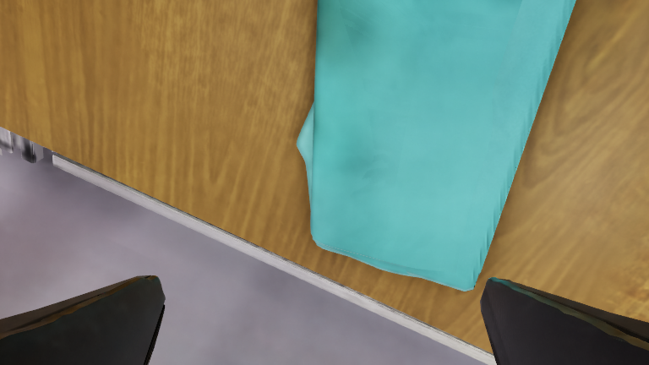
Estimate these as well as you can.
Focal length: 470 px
* **L/R offset from the gripper to the surface at (148,245):** left: 13 cm
* **the surface at (449,350) approach depth from the fingertips:** 11 cm
* **depth of the surface at (358,103):** 22 cm
* **lateral correction for the surface at (449,350):** right
